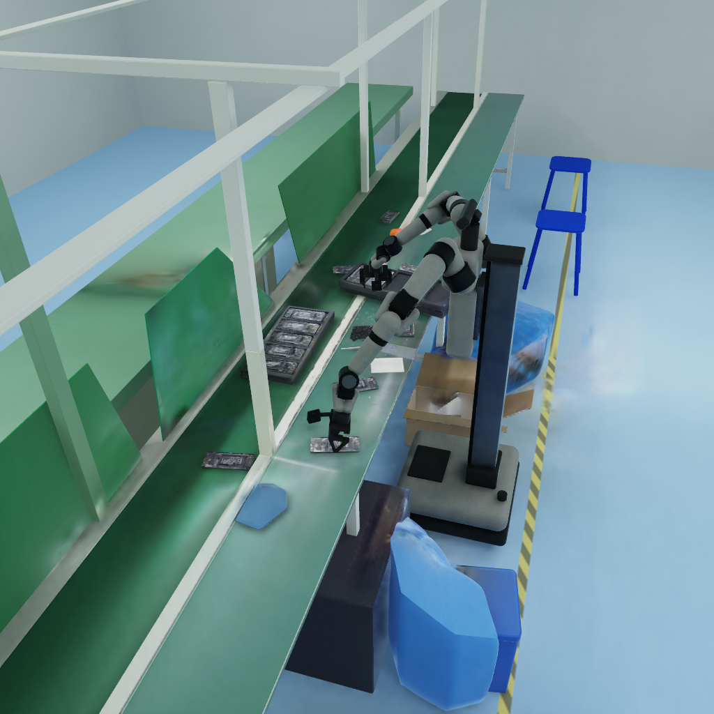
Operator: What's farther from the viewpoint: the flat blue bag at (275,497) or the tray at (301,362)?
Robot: The tray is more distant.
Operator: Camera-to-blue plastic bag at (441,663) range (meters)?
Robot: 2.13 m or so.
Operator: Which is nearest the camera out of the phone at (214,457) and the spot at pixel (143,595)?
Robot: The spot at pixel (143,595) is the nearer one.
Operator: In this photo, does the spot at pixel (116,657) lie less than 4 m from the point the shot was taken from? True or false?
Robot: True
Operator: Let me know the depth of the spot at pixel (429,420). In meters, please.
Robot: 3.20 m.
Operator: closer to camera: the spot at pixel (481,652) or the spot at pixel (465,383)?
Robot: the spot at pixel (481,652)
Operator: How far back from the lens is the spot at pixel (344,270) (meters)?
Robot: Maybe 3.39 m.
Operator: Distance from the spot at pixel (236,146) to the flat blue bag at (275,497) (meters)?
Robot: Somewhere around 1.20 m.
